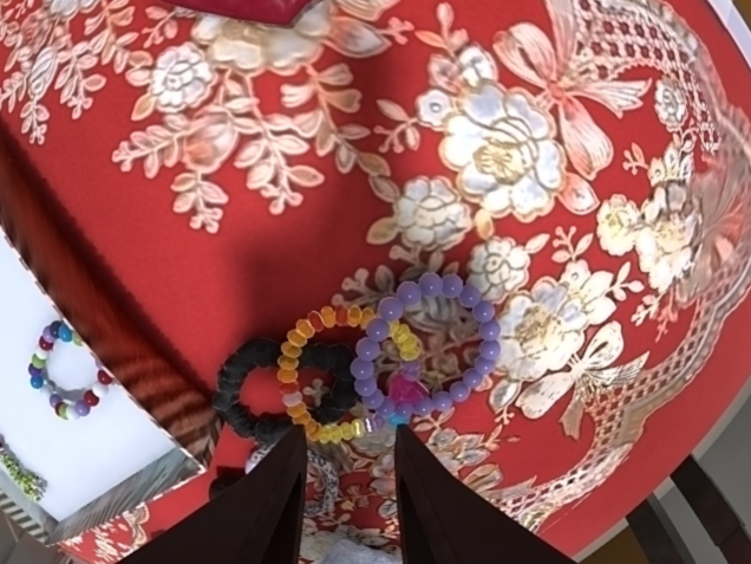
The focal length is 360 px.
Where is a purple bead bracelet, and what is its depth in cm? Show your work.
Position in the image: (363, 371)
Endpoints: (367, 406), (480, 293)
Size in the image = √((480 − 367)² + (406 − 293)²) = 160 px
Physical size ≈ 6.8 cm
Depth = focal length × physical size ÷ size in the image = 360 × 6.8 ÷ 160 = 15.3 cm
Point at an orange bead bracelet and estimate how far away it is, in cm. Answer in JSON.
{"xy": [407, 384], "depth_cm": 15.5}
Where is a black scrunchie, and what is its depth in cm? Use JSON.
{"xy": [227, 402], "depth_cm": 15.9}
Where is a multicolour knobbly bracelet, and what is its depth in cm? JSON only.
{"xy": [27, 481], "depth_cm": 20.8}
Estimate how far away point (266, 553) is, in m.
0.08
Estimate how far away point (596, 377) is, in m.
0.17
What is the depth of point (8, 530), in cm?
85.1
